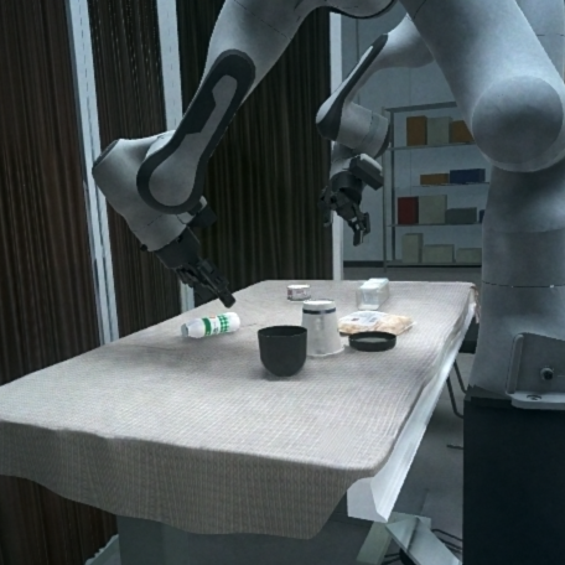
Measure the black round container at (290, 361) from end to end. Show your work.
Physical size: about 7.2 cm
Edge pixels: (258, 351), (307, 351)
Size in the image = 307 - 258 = 49 px
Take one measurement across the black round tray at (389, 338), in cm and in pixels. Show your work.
Physical size: about 8.0 cm
Edge pixels: (348, 341), (396, 341)
Size in the image = 396 - 348 = 48 px
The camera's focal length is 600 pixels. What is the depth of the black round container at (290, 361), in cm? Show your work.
Depth = focal length * physical size / size in the image = 600 * 7.2 / 49 = 88.2 cm
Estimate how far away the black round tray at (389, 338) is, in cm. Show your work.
Depth = focal length * physical size / size in the image = 600 * 8.0 / 48 = 100.0 cm
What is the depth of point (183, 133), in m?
0.868
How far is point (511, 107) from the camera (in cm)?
64.1
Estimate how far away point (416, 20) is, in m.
0.769
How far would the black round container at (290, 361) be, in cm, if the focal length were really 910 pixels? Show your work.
Depth = focal length * physical size / size in the image = 910 * 7.2 / 49 = 133.7 cm
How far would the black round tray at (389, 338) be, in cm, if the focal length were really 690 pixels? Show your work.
Depth = focal length * physical size / size in the image = 690 * 8.0 / 48 = 115.0 cm
